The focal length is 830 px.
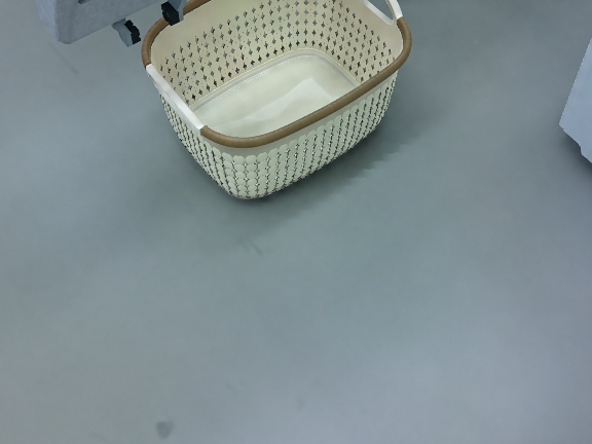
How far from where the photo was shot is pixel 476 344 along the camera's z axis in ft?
3.038

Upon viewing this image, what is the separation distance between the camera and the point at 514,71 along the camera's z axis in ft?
3.765

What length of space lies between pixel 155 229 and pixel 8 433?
0.934 feet

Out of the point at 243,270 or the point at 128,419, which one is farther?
the point at 243,270

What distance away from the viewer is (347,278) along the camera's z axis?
971 millimetres

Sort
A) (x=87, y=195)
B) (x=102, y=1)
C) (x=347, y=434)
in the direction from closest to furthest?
(x=102, y=1)
(x=347, y=434)
(x=87, y=195)

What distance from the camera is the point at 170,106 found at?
967 mm

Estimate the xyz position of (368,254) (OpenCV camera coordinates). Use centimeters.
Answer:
(8.7, 3.9, 98.8)

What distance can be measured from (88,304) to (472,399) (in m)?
0.443

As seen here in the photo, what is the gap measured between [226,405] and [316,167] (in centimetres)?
31.3

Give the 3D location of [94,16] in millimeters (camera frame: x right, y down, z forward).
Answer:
(-183, -186, 750)

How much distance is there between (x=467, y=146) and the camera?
1.077 metres

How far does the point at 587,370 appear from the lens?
0.910 meters

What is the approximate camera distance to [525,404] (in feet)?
2.916

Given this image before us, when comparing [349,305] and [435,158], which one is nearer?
[349,305]

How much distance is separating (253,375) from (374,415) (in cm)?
13.8

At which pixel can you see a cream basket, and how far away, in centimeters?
(282, 119), 108.5 centimeters

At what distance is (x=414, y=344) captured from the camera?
0.926 meters
